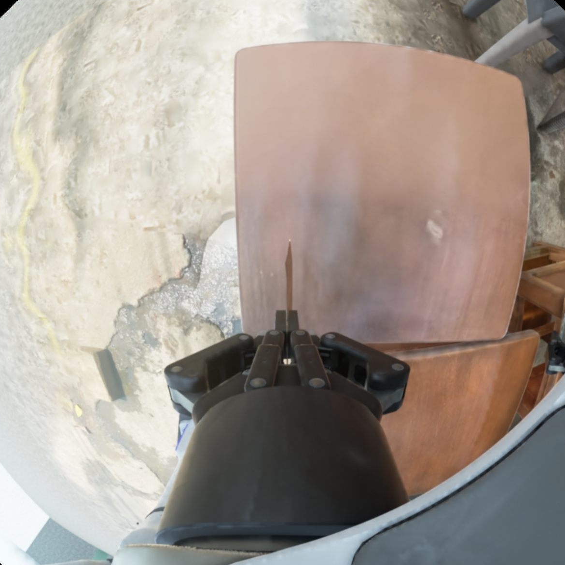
Between the point at [401, 154] and the point at [225, 481], the more distant from the lens is the point at [401, 154].
Given the point at [501, 73] and the point at [203, 239], the farther one from the lens is the point at [203, 239].
From where the picture was taken, the point at [273, 306] is about 352 mm away.
Seen from the camera, the point at [20, 294] lies at a depth of 1037 mm.
From where the picture was taken, the point at [359, 134] is about 274 mm away.
The actual distance between the point at [273, 306] and the point at [225, 481] is close to 305 mm.
